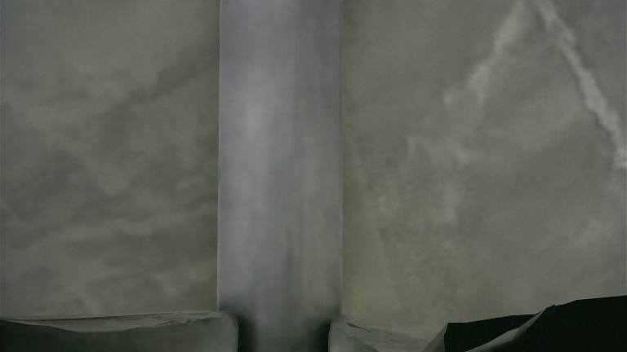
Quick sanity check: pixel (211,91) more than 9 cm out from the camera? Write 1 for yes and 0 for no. 1
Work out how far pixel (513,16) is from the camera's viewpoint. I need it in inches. The depth is 5.9 in.
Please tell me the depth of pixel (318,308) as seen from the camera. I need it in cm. Roughly 8.9 cm from the viewpoint.
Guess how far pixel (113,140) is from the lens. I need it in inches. Estimated at 5.8 in.
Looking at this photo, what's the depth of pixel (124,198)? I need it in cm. It's roughly 14.5 cm from the lens.
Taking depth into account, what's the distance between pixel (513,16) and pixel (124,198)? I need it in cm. roughly 9.1 cm
